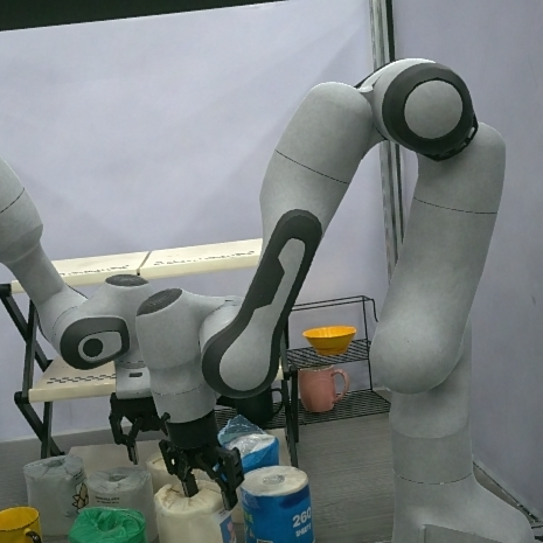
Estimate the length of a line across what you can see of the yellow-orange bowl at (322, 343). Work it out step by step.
True size ≈ 9.6 cm
Edges: (309, 343), (352, 338)
Size in the image = √((352 − 309)² + (343 − 338)²) = 43 px
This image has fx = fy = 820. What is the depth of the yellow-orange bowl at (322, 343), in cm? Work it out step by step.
Distance from the camera = focal length × true size ÷ size in the image = 820 × 9.6 ÷ 43 = 183.1 cm
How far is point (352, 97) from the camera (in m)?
1.025
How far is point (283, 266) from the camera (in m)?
1.027
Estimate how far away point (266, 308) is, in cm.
103.4
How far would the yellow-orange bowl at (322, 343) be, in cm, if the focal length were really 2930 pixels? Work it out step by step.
Distance from the camera = focal length × true size ÷ size in the image = 2930 × 9.6 ÷ 43 = 654.1 cm
